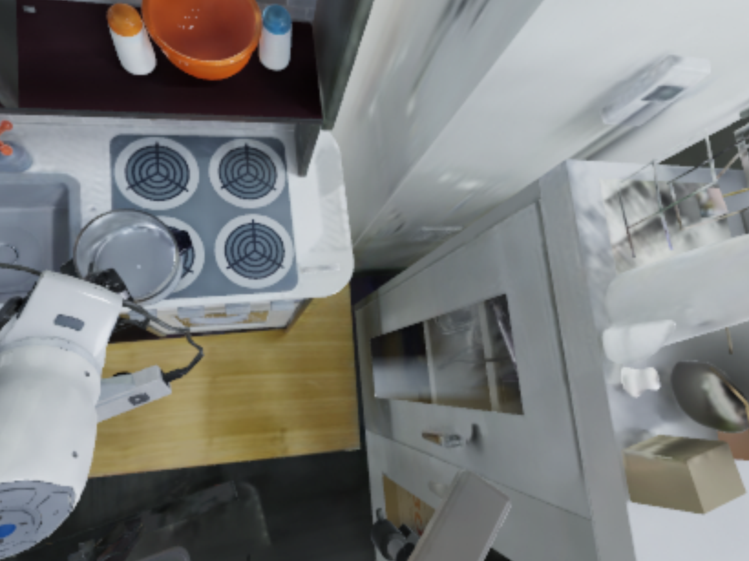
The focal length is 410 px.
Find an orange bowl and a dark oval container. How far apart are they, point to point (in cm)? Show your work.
Orange bowl: at (181, 19), depth ≈ 41.7 cm
Dark oval container: at (706, 384), depth ≈ 45.6 cm
Offset across the image ≈ 69.1 cm
Depth offset = 45.6 - 41.7 = 3.9 cm
Distance = √(offset across the image² + depth offset²) = √(69.1² + 3.9²) = 69.2 cm
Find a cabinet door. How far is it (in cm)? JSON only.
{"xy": [455, 366], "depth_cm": 82.0}
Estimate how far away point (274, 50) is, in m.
0.421
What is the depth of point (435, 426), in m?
0.911
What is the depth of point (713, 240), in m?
0.557
